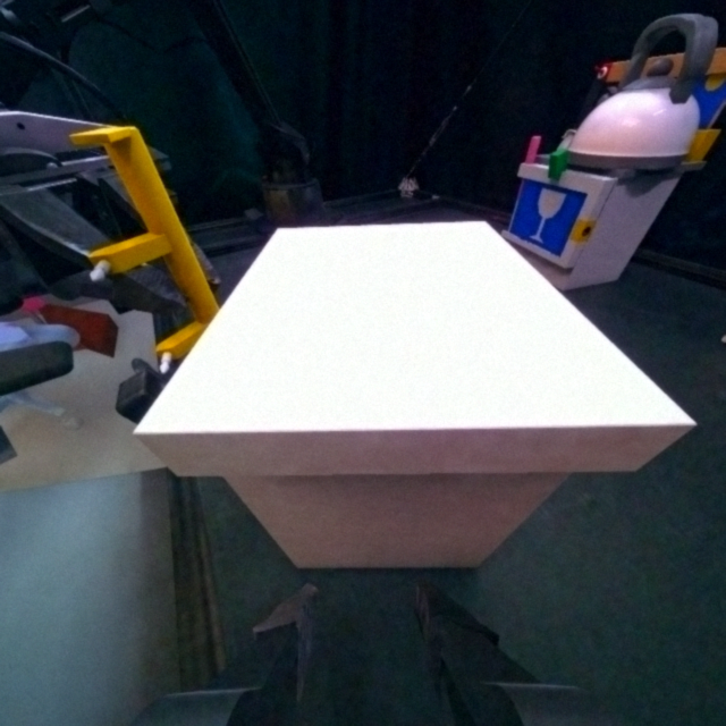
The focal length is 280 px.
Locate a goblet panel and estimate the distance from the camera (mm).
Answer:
[535, 212], 429 mm

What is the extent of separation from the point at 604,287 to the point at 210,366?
1.838ft

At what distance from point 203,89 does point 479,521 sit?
88.9 cm

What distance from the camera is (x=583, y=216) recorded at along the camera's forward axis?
0.36 metres

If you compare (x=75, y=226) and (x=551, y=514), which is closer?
(x=75, y=226)

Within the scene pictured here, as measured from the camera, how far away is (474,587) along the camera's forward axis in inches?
6.75

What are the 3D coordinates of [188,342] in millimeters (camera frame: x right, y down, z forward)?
(-97, -12, 156)

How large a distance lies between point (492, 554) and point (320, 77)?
37.53 inches

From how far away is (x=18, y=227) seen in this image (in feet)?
0.41

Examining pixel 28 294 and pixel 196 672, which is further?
pixel 28 294

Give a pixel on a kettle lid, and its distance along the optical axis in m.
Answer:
[660,78], 0.303 m

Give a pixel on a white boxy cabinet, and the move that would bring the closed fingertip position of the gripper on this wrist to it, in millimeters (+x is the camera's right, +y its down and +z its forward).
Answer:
[395,411], offset (6, -89, -60)

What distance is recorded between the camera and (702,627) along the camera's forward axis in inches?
6.10

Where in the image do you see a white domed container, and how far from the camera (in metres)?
[664,141], 0.304 metres

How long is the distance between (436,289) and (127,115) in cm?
78.7

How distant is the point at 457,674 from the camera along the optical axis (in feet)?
0.26

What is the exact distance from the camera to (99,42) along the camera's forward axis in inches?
18.65

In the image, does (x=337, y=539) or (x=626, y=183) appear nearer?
(x=337, y=539)

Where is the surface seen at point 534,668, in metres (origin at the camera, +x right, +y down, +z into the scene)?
(0.090, 0.160, 0.146)

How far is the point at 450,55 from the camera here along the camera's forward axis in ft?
2.14

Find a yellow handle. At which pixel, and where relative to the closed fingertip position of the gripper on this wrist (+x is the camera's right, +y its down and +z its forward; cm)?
(136, 158), offset (-9.1, -18.1, -1.0)

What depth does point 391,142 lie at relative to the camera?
31.94 inches

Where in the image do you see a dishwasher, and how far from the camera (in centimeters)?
(591,253), 39.5 centimeters
